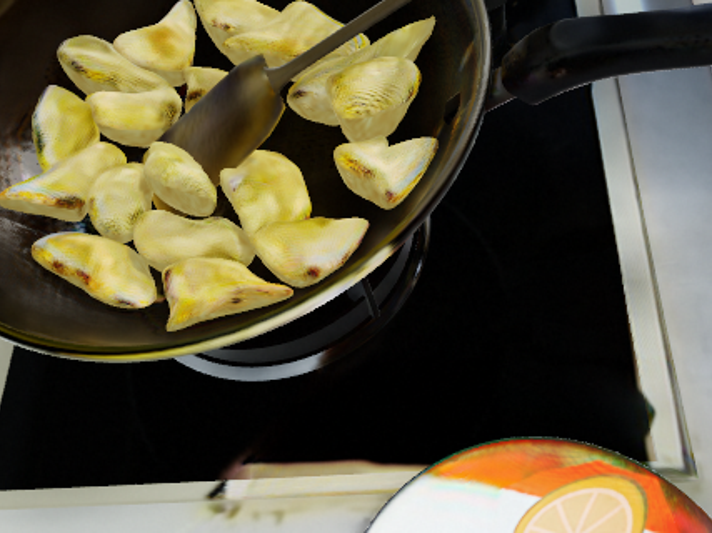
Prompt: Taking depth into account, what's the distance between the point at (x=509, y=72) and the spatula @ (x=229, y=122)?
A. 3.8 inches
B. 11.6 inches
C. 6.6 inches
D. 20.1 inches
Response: C. 6.6 inches

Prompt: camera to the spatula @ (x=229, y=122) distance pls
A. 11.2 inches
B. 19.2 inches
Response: B. 19.2 inches

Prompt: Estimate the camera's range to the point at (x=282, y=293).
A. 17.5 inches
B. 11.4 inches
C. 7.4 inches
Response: A. 17.5 inches

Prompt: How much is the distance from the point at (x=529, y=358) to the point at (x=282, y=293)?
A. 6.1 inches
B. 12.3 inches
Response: A. 6.1 inches

